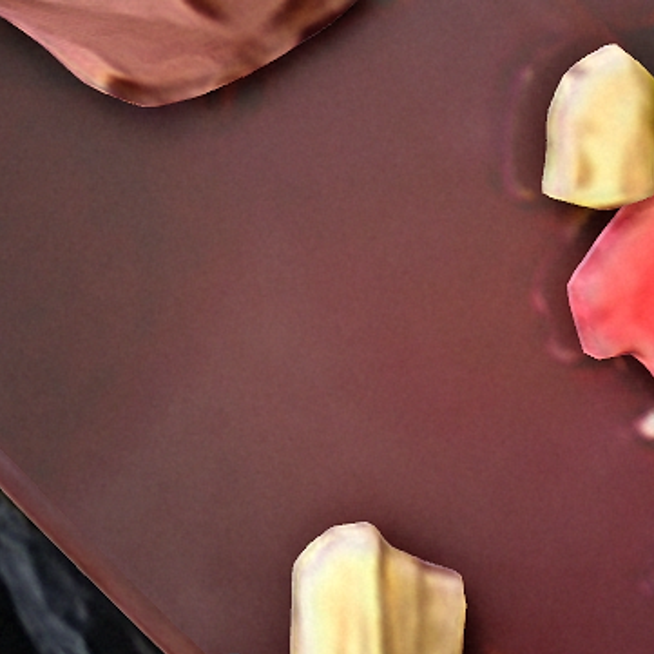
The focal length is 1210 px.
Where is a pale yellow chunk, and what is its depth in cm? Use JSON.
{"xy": [357, 589], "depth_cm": 16.2}
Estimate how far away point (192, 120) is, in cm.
16.5
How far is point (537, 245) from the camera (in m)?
0.167
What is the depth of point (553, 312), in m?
0.167
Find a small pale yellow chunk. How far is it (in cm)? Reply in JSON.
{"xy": [587, 105], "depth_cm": 15.9}
